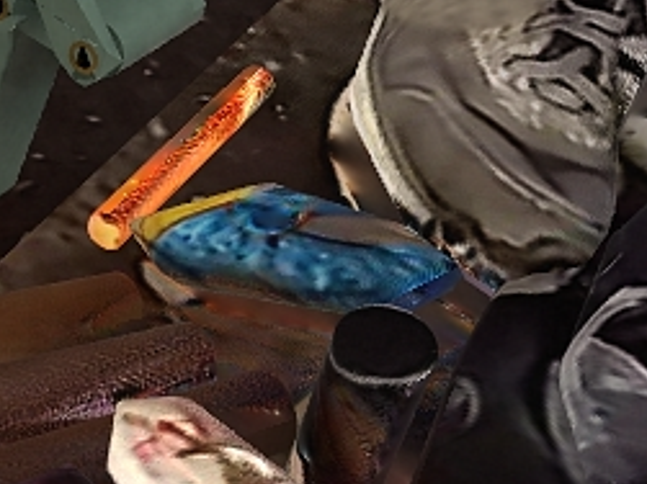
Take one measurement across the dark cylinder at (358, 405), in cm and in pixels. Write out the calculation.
Physical size ≈ 2.8 cm
Edges: (314, 387), (407, 427)
Size in pixels = sqrt((407 - 314)^2 + (427 - 387)^2) = 101 px
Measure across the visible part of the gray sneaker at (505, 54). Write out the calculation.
Physical size ≈ 9.8 cm
Edges: (373, 21), (641, 88)
Size in pixels = sqrt((641 - 373)^2 + (88 - 21)^2) = 276 px
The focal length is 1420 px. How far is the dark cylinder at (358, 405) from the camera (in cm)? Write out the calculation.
Distance from the camera = focal length * physical size / size in pixels = 1420 * 2.8 / 101 = 39.4 cm
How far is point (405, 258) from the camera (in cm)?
41.9
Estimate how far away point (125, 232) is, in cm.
46.2
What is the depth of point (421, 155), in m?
0.47
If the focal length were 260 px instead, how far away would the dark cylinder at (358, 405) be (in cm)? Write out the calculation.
Distance from the camera = focal length * physical size / size in pixels = 260 * 2.8 / 101 = 7.2 cm
